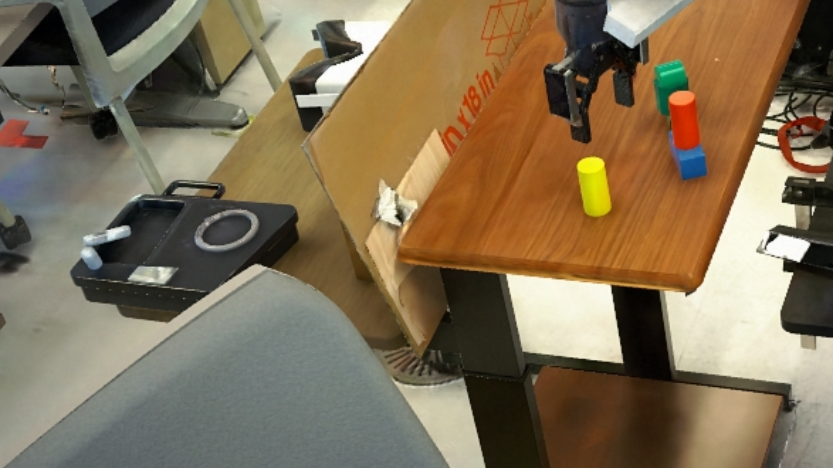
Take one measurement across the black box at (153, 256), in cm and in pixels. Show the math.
Actual size: about 24.8 cm
Endpoints: (82, 293), (259, 202)
Size in pixels = sqrt((259 - 82)^2 + (293 - 202)^2) = 199 px
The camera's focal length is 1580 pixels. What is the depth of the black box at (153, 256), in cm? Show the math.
Depth = focal length * actual size / size in pixels = 1580 * 24.8 / 199 = 196.9 cm
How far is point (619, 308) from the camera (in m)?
2.457
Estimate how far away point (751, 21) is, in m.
2.005
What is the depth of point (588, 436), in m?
2.456
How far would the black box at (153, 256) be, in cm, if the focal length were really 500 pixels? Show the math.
Depth = focal length * actual size / size in pixels = 500 * 24.8 / 199 = 62.3 cm
